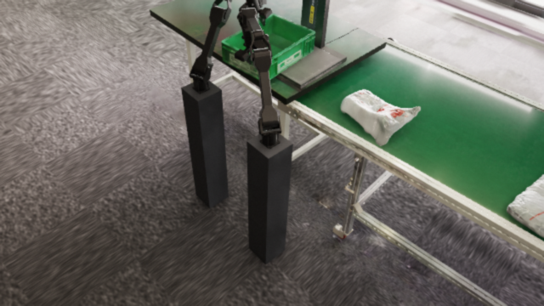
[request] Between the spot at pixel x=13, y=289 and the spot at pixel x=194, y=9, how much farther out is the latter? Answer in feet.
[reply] 1.6 ft.
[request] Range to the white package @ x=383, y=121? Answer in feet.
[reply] 6.8 ft.
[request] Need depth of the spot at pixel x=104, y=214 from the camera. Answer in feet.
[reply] 8.7 ft.
